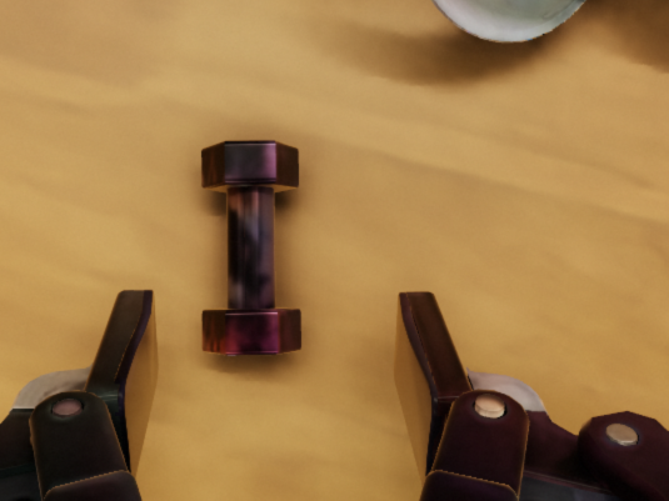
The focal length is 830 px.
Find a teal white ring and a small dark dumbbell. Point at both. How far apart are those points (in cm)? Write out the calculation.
Teal white ring: pixel (530, 23), depth ≈ 19.8 cm
Small dark dumbbell: pixel (250, 266), depth ≈ 18.7 cm
Gap across the image ≈ 8.8 cm
Depth gap = 19.8 - 18.7 = 1.1 cm
Distance = sqrt(gap across the image^2 + depth gap^2) = sqrt(8.8^2 + 1.1^2) = 8.9 cm
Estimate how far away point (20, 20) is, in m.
0.21
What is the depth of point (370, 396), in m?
0.20
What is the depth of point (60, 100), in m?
0.21
